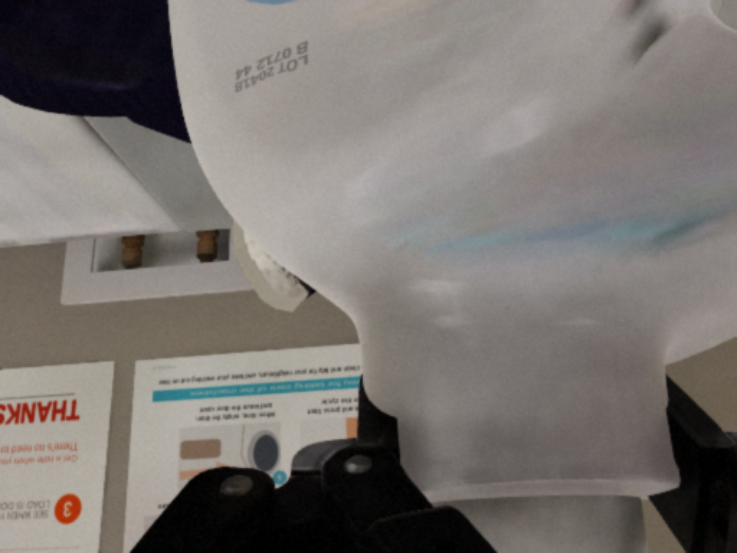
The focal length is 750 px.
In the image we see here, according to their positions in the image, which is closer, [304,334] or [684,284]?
[684,284]

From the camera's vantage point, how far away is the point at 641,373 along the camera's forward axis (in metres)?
0.137

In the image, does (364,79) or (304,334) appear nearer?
(364,79)

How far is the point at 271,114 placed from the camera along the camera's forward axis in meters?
0.146

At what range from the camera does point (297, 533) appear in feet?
0.363

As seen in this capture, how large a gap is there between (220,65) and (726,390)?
0.813 metres

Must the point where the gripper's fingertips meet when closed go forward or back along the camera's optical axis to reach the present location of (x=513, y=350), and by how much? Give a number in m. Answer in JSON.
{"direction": "back", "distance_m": 0.036}

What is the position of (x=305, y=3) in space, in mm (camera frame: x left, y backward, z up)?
(13, -150, 55)

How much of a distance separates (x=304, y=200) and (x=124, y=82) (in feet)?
0.835

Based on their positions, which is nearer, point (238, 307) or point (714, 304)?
point (714, 304)

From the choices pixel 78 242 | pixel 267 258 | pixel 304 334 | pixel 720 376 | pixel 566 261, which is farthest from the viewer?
pixel 78 242

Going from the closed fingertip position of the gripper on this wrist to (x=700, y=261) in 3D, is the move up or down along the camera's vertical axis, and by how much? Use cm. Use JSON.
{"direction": "up", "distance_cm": 3.1}

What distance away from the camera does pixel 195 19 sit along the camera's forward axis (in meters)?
0.169

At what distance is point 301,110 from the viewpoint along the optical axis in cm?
14.1

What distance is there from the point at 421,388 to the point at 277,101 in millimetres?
61

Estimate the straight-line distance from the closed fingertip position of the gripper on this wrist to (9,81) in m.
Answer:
0.291

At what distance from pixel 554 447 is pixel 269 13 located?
102 mm

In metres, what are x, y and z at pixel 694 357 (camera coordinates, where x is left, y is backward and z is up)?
(-0.367, -0.848, -0.092)

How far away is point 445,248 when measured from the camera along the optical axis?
0.130m

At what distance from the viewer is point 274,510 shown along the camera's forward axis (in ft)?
0.364

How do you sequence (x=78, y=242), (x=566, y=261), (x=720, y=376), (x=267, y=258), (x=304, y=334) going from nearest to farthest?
(x=566, y=261) → (x=267, y=258) → (x=720, y=376) → (x=304, y=334) → (x=78, y=242)

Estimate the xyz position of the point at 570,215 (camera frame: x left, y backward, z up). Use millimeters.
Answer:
(-35, -128, 10)

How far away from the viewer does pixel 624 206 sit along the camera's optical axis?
0.127 m

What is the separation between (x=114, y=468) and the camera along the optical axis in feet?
3.014

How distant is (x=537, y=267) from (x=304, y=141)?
48mm

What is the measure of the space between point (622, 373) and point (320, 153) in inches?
2.63

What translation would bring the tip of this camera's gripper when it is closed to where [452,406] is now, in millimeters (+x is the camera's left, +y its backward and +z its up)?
(15, 36, 6)
